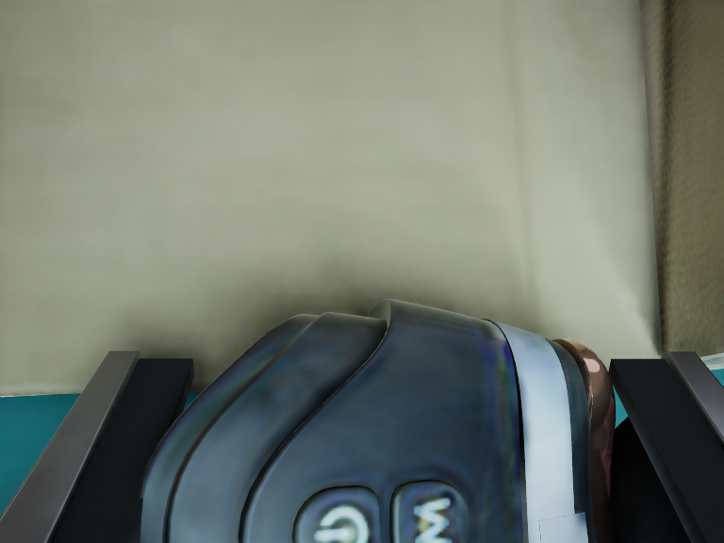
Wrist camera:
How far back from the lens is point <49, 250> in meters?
~0.132 metres
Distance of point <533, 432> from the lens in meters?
~0.088 metres
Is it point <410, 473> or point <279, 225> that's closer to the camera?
Point <410, 473>
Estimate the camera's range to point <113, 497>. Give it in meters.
~0.076 metres
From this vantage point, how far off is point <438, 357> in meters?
~0.087 metres
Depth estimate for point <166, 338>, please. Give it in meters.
~0.131 metres
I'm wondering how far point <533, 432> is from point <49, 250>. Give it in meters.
~0.095 metres
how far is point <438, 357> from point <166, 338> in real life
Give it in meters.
~0.064 metres
